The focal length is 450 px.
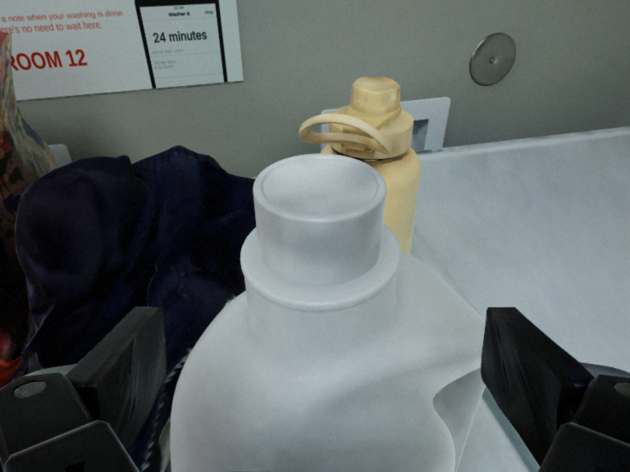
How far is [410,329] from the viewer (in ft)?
0.576

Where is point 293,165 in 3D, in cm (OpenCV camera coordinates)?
(-0.8, -2.6, 16.6)

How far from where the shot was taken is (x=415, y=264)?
227mm

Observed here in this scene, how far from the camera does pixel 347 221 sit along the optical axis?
0.451 ft

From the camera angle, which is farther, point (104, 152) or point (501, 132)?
point (501, 132)

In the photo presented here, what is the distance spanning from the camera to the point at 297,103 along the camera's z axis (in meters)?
0.862

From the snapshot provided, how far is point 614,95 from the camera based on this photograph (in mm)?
1069

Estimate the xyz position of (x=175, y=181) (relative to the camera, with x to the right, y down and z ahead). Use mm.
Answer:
(-140, -55, 453)

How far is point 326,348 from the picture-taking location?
0.158m

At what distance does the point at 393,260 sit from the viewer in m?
0.162

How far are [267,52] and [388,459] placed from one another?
74.5 centimetres

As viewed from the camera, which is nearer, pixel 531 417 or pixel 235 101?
pixel 531 417

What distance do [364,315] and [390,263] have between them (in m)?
0.021

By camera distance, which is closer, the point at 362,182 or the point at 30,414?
the point at 30,414

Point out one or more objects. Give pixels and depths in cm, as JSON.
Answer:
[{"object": "dark garment", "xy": [91, 225], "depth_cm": 34.5}]

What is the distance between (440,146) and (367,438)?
36.05 inches

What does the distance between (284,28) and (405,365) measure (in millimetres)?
738

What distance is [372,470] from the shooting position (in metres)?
0.182
